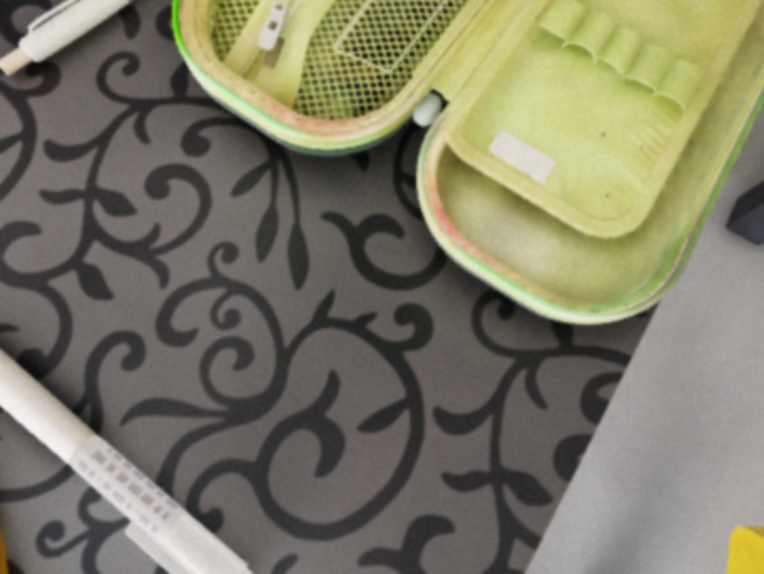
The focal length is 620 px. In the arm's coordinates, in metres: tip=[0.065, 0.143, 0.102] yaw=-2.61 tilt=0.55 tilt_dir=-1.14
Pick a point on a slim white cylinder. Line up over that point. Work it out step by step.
Slim white cylinder: at (134, 496)
Spot straight below the gripper: (368, 494)
Gap right in the picture ≈ -0.071 m
Gap up in the picture ≈ 0.000 m
Picture right, in the arm's axes = (cos(yaw), sin(yaw)) = (cos(-2.61), sin(-2.61)) = (-0.862, -0.507)
Picture up, in the arm's axes = (-sin(yaw), cos(yaw)) = (0.507, -0.862)
Move = gap right × picture right + gap up × picture up = -0.071 × (-0.862, -0.507) + 0.000 × (0.507, -0.862) = (0.061, 0.036) m
New position = tip + move = (0.065, 0.143) + (0.061, 0.036) = (0.126, 0.179) m
Distance to move = √(0.061² + 0.036²) = 0.071 m
Lined up before moving (within 0.02 m)? 0.071 ≥ 0.02, so no
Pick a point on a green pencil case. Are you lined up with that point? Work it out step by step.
Green pencil case: at (303, 35)
Spot straight below the gripper: (368, 494)
Gap right in the picture ≈ -0.027 m
Gap up in the picture ≈ 0.157 m
Picture right, in the arm's axes = (cos(yaw), sin(yaw)) = (cos(-2.61), sin(-2.61)) = (-0.862, -0.507)
Picture up, in the arm's axes = (-sin(yaw), cos(yaw)) = (0.507, -0.862)
Move = gap right × picture right + gap up × picture up = -0.027 × (-0.862, -0.507) + 0.157 × (0.507, -0.862) = (0.103, -0.122) m
New position = tip + move = (0.065, 0.143) + (0.103, -0.122) = (0.168, 0.021) m
Distance to move = √(0.103² + (-0.122)²) = 0.160 m
Lined up (within 0.02 m)? 0.160 ≥ 0.02, so no
